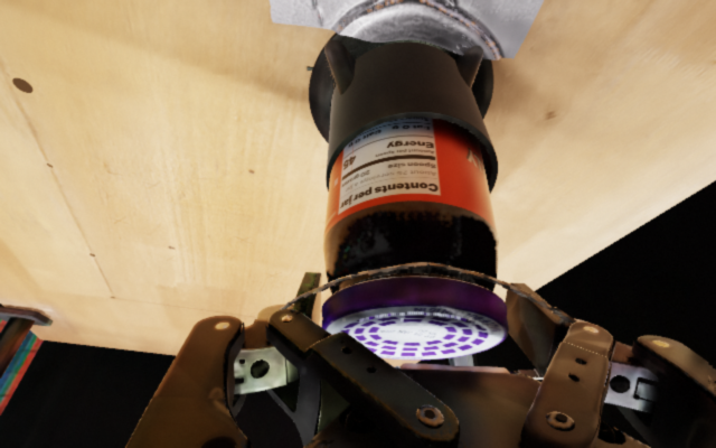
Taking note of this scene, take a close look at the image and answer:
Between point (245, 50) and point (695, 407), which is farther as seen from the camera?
point (245, 50)

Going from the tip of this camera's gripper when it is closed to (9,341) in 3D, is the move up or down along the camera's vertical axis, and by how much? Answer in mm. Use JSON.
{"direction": "down", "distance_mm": 116}

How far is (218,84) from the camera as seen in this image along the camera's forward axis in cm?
20.0

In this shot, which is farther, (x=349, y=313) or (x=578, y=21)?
(x=578, y=21)

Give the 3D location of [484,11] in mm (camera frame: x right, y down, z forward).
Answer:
(60, -100, 167)

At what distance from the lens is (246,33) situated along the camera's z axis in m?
0.177

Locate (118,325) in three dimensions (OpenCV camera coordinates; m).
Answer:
(-0.341, 0.144, 0.501)

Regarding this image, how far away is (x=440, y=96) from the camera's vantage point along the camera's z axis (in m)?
0.142

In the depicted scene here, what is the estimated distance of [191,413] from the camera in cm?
7.3

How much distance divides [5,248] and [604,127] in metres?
0.519

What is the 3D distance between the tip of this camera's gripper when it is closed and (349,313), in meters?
0.069

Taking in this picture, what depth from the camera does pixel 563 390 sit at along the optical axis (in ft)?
0.263

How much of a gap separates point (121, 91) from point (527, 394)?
0.246m

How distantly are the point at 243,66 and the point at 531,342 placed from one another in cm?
19.2

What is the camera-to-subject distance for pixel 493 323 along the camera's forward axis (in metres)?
0.111

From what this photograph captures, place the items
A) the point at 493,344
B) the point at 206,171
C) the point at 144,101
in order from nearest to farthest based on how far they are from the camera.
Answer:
the point at 493,344 → the point at 144,101 → the point at 206,171

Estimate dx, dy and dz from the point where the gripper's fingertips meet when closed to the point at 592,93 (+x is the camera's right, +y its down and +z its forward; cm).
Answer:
(10.8, -10.4, 2.7)

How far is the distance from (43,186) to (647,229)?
754 millimetres

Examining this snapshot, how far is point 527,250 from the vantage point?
0.325m

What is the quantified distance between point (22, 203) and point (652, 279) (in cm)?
76.0

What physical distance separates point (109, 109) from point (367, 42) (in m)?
0.163

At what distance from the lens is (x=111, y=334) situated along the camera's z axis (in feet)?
1.741

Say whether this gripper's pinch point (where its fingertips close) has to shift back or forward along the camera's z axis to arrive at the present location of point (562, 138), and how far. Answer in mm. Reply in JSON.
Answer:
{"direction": "forward", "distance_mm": 52}

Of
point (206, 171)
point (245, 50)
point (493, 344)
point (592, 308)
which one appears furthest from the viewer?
point (592, 308)

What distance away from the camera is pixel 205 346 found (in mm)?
94

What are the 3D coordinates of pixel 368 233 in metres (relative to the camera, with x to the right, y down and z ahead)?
(0.004, 0.003, 0.118)

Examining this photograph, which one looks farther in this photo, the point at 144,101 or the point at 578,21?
the point at 144,101
